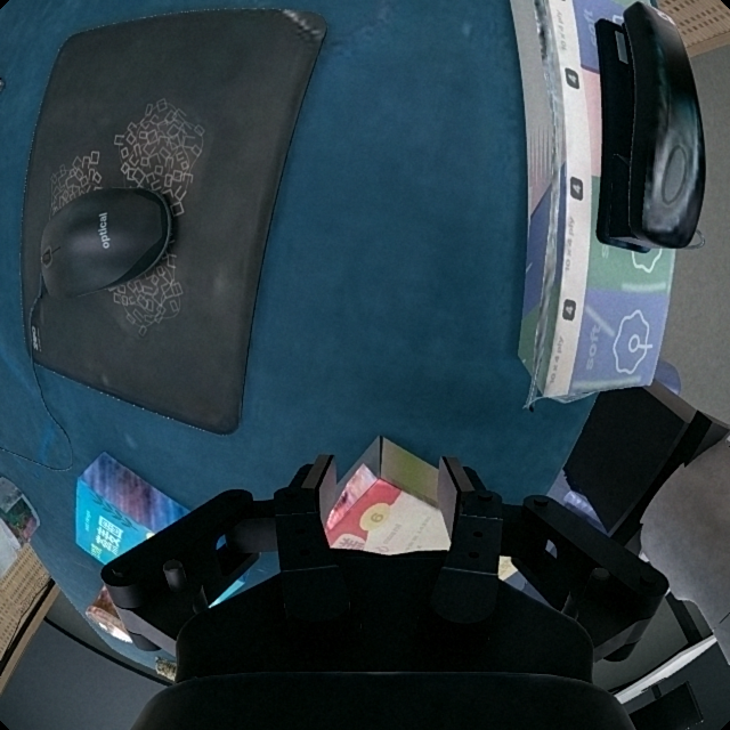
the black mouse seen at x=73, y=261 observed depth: 144 mm.
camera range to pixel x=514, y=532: 96 mm.
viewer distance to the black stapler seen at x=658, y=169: 80 mm.
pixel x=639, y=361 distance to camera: 149 mm.
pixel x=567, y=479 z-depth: 449 mm.
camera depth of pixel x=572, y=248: 130 mm.
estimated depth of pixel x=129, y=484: 244 mm.
